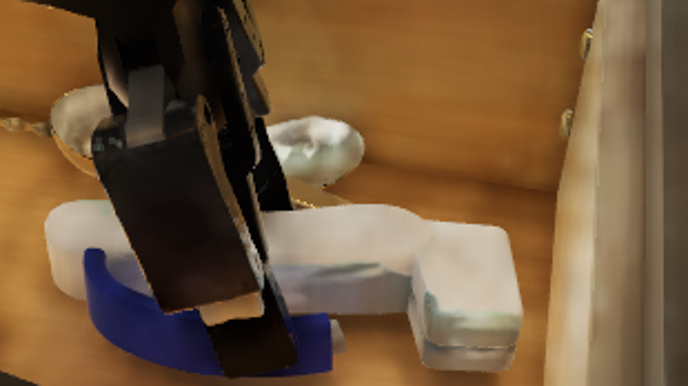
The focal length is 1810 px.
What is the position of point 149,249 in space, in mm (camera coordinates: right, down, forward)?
(-48, 14, 443)

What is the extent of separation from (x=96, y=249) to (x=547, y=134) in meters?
0.162

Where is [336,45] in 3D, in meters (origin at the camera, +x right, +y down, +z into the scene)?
(-0.003, -0.049, 0.594)

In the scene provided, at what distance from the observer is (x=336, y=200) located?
58.9 cm

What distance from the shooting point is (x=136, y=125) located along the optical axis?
0.426 meters

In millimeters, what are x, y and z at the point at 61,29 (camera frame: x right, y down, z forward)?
(-96, -55, 605)

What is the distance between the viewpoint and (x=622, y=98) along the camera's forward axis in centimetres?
50.5

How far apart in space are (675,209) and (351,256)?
0.432 feet

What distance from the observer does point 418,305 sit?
52.7cm

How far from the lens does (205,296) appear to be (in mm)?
455

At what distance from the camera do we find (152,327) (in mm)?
514

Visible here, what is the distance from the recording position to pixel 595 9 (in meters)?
0.574

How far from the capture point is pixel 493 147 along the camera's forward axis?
0.610m

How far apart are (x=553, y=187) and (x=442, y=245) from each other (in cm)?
9.3

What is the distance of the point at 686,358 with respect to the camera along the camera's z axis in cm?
38.4
